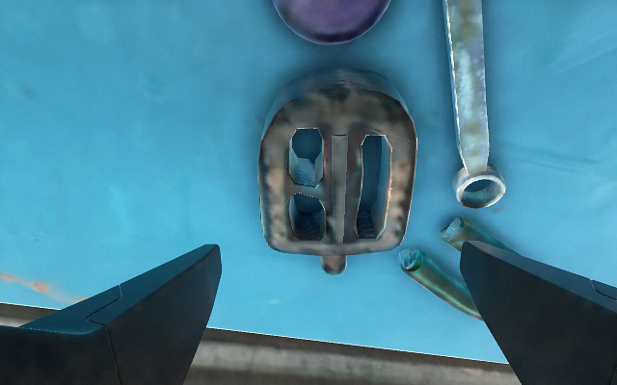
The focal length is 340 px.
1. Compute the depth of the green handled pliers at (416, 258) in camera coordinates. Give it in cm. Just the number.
18.4
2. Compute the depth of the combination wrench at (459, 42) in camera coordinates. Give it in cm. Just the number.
11.3
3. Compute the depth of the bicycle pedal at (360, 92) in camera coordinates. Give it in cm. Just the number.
11.1
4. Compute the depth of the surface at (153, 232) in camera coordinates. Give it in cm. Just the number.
18.4
